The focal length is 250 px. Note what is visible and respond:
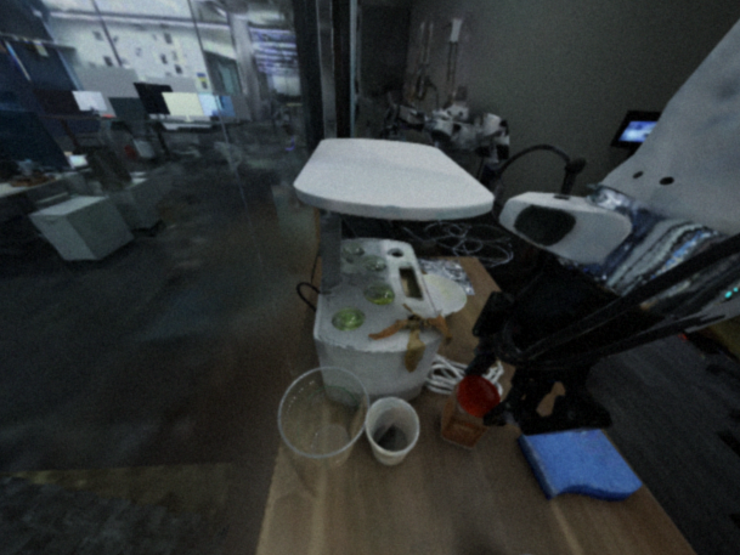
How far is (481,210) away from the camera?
0.190 metres

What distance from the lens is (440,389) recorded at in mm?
379

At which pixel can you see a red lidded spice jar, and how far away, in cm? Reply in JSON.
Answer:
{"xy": [452, 414], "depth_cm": 28.5}

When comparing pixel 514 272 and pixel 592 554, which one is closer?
pixel 592 554

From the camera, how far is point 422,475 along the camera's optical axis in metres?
0.294

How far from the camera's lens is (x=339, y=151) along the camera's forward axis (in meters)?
0.289

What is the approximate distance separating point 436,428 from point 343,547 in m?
0.165

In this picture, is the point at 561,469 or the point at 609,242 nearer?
the point at 609,242

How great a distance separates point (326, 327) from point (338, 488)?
0.187 m

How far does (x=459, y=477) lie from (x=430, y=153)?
1.308 ft

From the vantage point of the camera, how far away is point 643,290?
9.3cm

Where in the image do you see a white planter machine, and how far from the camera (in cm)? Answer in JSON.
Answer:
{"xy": [383, 163], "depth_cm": 25.7}

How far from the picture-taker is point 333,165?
0.238 m

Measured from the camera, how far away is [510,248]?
0.985 meters

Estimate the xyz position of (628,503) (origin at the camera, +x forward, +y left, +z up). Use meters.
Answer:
(0.278, -0.300, -0.261)

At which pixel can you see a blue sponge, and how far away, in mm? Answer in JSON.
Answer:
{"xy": [566, 465], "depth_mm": 289}

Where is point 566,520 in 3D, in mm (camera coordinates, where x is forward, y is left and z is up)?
(265, -217, -267)

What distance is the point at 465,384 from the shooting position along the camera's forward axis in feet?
0.907

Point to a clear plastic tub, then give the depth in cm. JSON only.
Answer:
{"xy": [317, 402], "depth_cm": 31.0}

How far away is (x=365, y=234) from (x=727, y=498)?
206.3 centimetres

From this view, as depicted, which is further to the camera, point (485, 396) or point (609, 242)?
point (485, 396)
